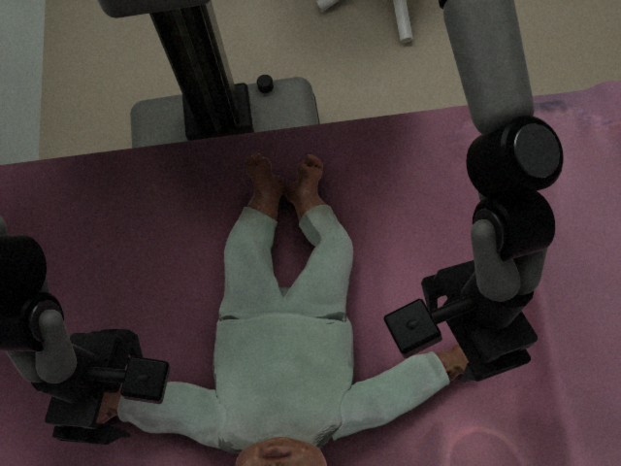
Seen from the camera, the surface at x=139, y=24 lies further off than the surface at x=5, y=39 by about 0.27 meters.
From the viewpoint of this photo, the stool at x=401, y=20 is 1.89 meters away.
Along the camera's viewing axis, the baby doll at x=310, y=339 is 0.81 meters out.
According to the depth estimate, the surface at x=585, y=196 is 0.92 meters from the camera.
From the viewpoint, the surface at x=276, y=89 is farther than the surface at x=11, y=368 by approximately 0.79 meters.
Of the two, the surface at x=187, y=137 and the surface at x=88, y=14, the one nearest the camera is the surface at x=187, y=137.
